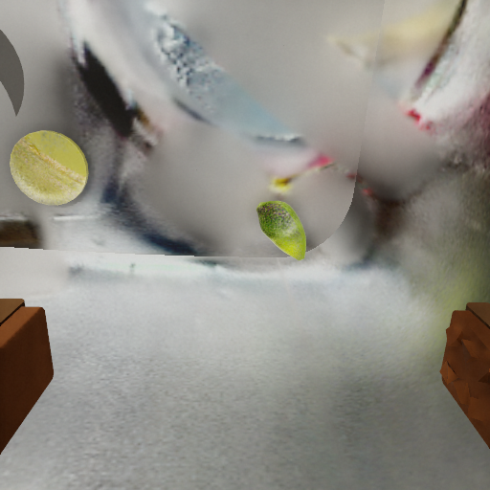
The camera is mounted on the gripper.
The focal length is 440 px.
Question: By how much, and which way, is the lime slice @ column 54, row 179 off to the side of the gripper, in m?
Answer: 0.109 m left

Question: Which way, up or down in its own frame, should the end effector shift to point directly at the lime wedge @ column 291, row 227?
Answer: down

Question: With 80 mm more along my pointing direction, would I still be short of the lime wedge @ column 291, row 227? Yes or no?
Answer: yes

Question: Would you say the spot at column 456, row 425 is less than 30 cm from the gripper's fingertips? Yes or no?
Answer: yes

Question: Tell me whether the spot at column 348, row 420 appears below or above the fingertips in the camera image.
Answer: below

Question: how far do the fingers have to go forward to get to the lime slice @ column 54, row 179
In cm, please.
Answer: 19.2 cm

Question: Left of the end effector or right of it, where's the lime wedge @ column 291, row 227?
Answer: right

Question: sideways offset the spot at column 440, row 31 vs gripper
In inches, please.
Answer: 3.9 in right

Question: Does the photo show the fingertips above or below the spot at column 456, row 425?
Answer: above

